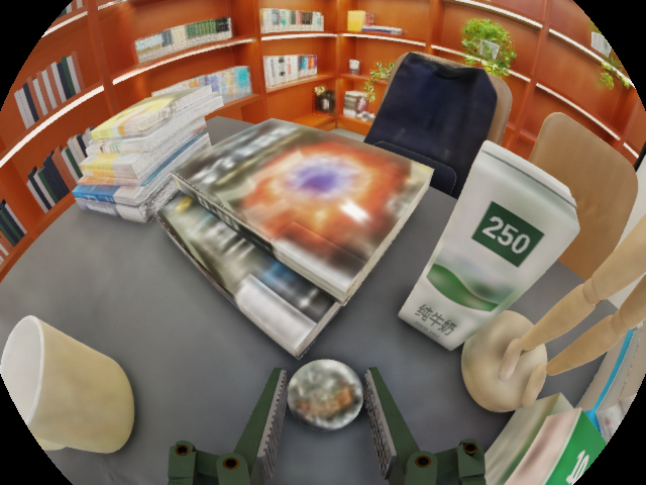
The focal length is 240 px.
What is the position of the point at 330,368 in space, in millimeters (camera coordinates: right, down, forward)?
(5, 80, 139)

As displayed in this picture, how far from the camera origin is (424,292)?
136mm

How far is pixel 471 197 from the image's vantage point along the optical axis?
3.26 inches

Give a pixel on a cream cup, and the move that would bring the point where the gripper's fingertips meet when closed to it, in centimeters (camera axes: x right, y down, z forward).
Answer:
(99, 395), offset (-14.6, 1.1, -4.8)

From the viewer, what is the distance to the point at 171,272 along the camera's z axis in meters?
0.201

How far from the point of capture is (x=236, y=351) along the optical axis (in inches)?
6.14

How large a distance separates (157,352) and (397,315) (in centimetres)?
19.6

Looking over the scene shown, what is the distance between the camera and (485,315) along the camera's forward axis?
110 mm

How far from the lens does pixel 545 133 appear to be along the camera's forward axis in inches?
14.44

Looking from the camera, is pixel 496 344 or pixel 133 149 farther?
pixel 133 149

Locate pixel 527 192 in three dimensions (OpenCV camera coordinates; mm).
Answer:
(75, -18, 64)

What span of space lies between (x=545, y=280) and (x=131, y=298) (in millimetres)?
438

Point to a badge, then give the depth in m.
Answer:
[314, 394], 0.128 m

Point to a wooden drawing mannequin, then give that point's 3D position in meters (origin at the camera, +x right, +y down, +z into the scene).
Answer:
(492, 379), at (0.116, 0.094, 0.117)

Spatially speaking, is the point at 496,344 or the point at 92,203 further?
the point at 92,203

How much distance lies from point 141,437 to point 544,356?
0.319 metres

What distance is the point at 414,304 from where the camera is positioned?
0.150 metres

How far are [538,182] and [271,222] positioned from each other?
0.160 metres

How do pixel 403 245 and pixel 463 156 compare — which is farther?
pixel 463 156

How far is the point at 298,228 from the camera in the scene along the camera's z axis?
0.162m

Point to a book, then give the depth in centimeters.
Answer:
(355, 215), 17.1 centimeters
